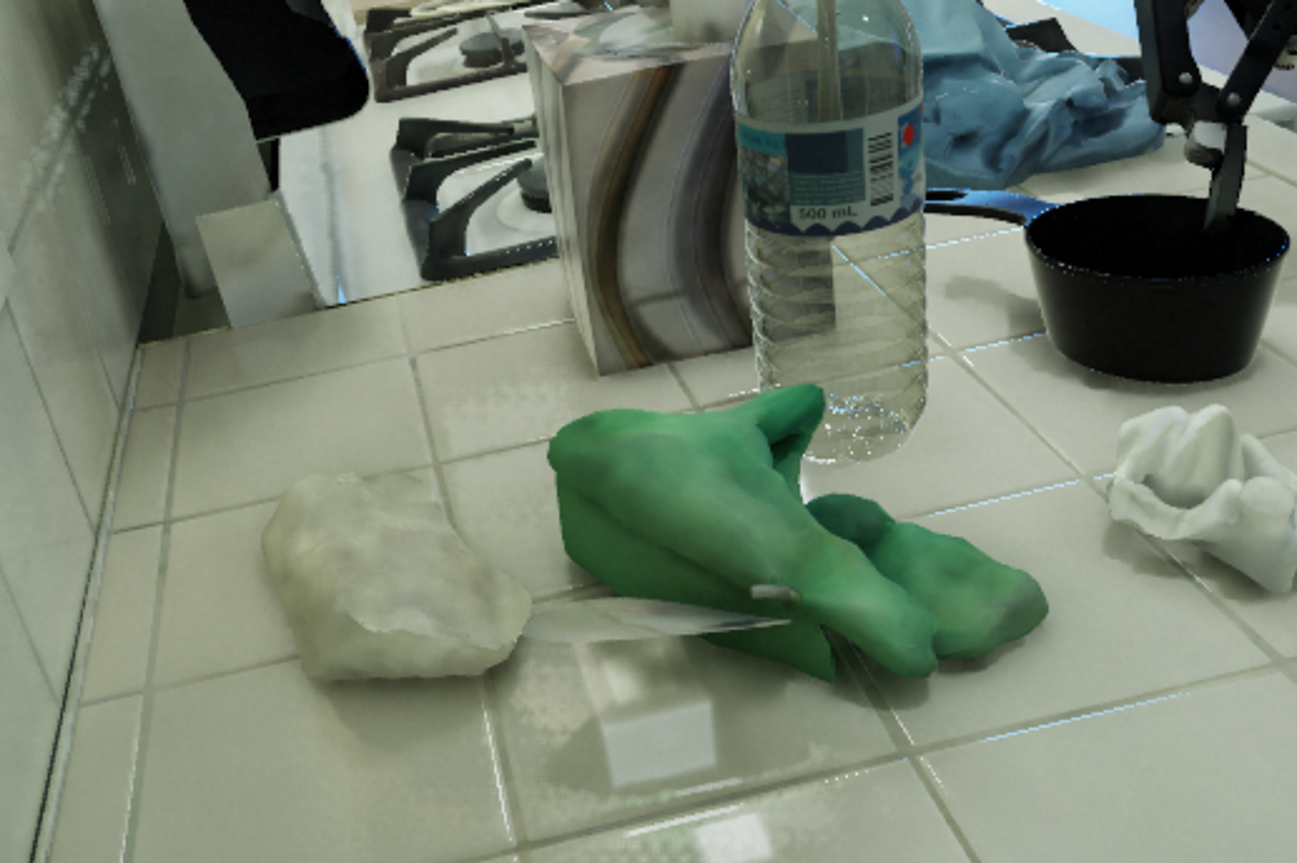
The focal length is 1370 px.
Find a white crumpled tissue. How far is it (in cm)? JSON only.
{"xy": [1222, 480], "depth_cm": 42.9}
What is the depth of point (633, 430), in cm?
46.3
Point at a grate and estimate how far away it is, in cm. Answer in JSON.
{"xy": [382, 71], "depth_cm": 111.7}
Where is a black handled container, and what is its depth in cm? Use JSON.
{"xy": [1192, 299], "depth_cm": 49.9}
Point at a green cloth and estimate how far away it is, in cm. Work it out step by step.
Location: (706, 545)
Edge pixels: (557, 495), (990, 557)
Span in the image = √((990 - 557)² + (557 - 495)²) = 437 px
Actual span ≈ 14.1 cm
Distance from the camera = focal length · actual span / span in the image = 1370 · 14.1 / 437 = 44.2 cm
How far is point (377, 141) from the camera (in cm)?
103.1
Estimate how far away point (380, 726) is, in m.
0.421
